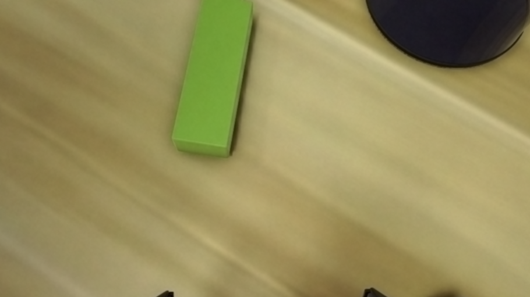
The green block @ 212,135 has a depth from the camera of 15.8 cm.
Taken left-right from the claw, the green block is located 2.0 cm left.
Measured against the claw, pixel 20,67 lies left.
